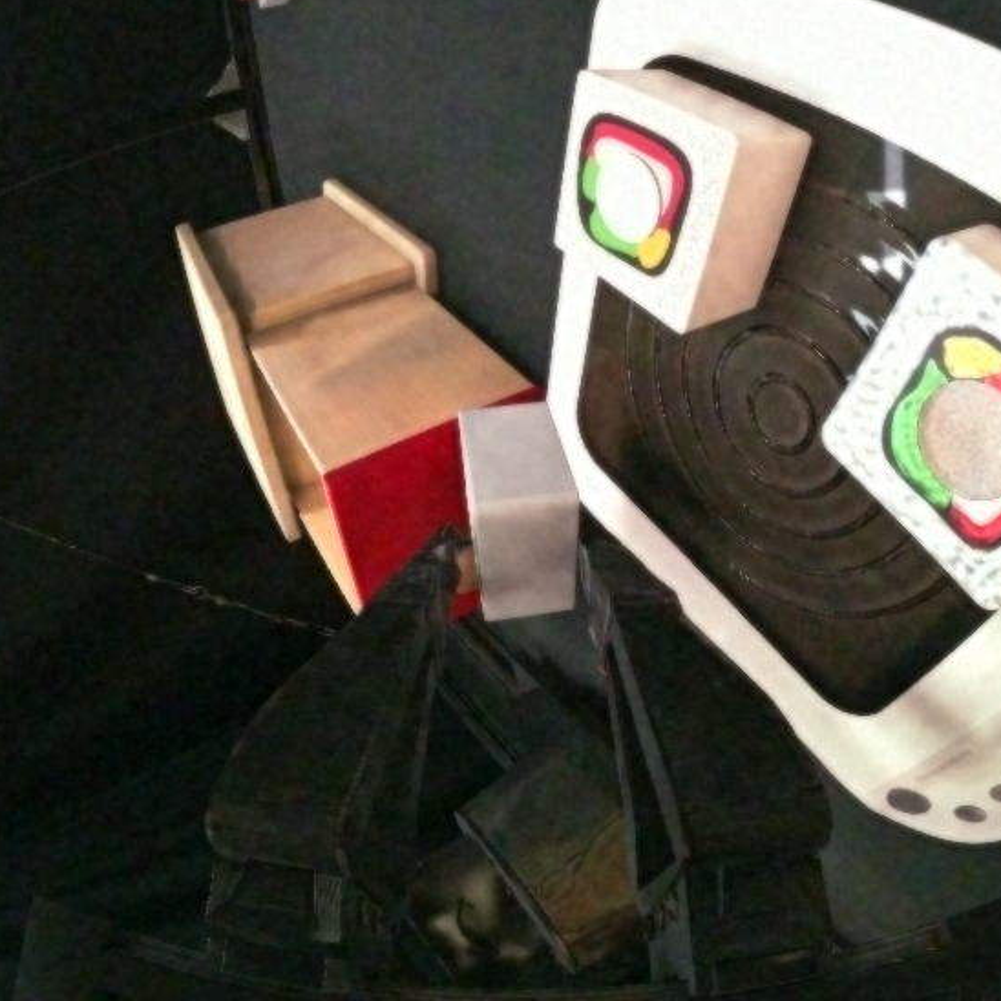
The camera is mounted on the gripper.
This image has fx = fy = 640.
Length of the white block near (543, 561)? (in cm) -> Maybe 4.8 centimeters.
Edge to edge, how wide is the white block near (543, 561)? (in cm) -> I'd put it at 2.1 centimeters.
The white sushi slice near (669, 218) is how far from the camera? (in cm) -> It's roughly 9.5 centimeters from the lens.
Please estimate how far the white block near (543, 561) lies from the white sushi slice near (669, 218). (in cm) -> It comes to 7.3 centimeters.
